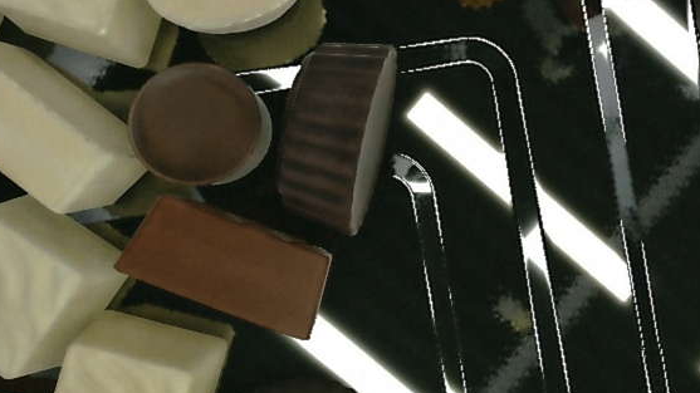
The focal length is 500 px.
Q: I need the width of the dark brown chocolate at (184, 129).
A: 24 millimeters
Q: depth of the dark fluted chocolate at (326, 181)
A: 87 millimeters.
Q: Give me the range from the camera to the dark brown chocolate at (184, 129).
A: Its depth is about 91 millimeters.
